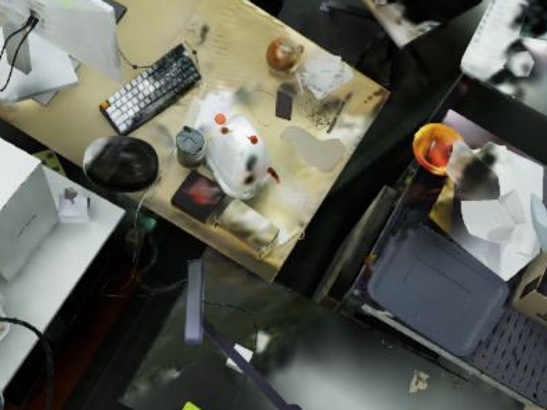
Query: the camera and pixel (420, 402) more than 1.3 metres apart?
Result: Yes.
Query: For the log: distance between the black box at (194, 193) and pixel (75, 7)? Measure in meters.
Result: 0.59
Query: Tell me the distance from the viewpoint to the keyboard at (176, 72). Measure in meters.
Result: 2.38
Query: How much distance separates the camera from the black box at (194, 193)? Measure in meters.
Result: 2.22
Query: What is the direct line distance between the keyboard at (176, 72) and pixel (463, 308)? Measure in meters.
Result: 1.11
Query: How far does pixel (515, 376) lie from the point of view of this shot? Measure in meters.
Result: 2.14
Query: Depth of pixel (427, 183) from the viewer? Measure in meters.
Result: 2.32
